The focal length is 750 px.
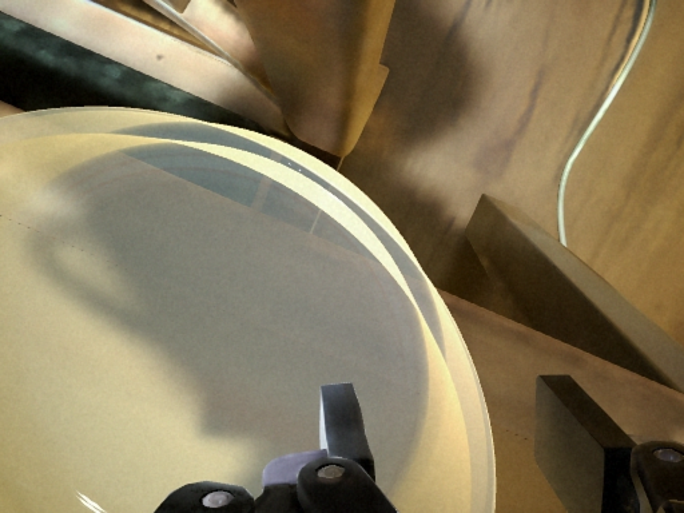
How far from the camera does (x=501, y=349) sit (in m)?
0.221

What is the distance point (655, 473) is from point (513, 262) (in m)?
0.575

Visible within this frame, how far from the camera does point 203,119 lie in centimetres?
50.3

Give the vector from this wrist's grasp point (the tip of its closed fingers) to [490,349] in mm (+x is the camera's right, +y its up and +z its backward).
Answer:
(21, 8, -51)

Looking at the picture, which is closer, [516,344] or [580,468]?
[580,468]

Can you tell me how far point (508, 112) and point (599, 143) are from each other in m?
0.123

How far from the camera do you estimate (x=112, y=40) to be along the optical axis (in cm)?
51.5

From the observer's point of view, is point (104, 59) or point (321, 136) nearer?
point (321, 136)

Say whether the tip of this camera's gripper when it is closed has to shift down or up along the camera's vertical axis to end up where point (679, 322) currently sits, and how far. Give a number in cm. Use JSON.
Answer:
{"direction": "down", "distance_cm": 5.3}

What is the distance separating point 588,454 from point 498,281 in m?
0.575

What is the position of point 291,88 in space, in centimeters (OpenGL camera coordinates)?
(-1.6, 5.4, -23.9)

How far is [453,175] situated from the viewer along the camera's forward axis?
0.978 m

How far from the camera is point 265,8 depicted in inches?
5.88

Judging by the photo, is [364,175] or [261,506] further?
[364,175]

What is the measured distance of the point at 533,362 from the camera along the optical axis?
0.221 m

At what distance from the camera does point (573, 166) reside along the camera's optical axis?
966 millimetres

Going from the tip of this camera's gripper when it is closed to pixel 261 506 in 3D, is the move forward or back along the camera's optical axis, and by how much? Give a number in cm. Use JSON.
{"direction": "back", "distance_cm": 4.9}

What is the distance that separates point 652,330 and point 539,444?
0.321m

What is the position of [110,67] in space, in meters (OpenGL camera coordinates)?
(-0.157, 0.128, -0.504)

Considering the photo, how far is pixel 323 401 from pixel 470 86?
0.853 meters

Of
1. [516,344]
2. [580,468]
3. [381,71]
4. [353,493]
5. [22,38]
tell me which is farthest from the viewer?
[381,71]

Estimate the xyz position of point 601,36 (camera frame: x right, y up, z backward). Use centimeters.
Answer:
(32.4, 27.4, -92.9)

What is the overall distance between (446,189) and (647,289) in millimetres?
301

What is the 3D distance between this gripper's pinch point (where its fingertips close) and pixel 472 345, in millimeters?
54

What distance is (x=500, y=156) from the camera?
38.14 inches

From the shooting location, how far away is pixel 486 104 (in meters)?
0.955

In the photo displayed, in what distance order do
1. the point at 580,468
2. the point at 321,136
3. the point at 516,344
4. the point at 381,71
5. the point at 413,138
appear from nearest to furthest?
the point at 580,468 < the point at 516,344 < the point at 321,136 < the point at 381,71 < the point at 413,138
